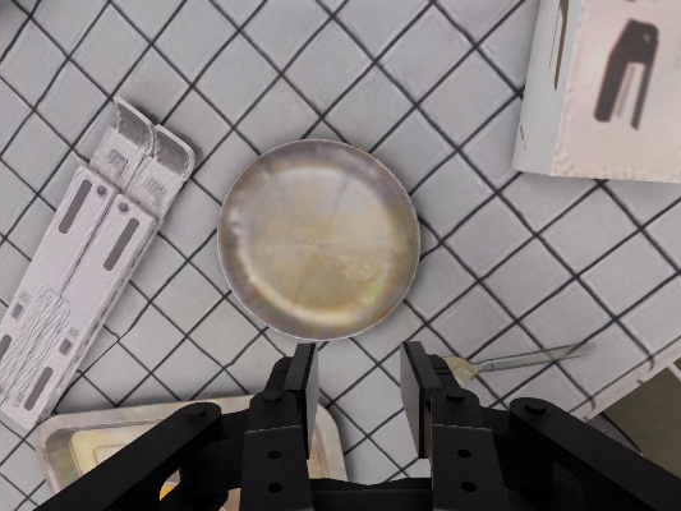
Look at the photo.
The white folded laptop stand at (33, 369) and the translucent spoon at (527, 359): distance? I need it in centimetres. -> 37.1
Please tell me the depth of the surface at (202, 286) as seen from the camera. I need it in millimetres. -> 323
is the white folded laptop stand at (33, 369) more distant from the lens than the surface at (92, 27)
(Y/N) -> Y
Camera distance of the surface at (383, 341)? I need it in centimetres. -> 31.6
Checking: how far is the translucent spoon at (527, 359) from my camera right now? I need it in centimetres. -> 29.9
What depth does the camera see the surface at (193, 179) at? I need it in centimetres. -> 30.5
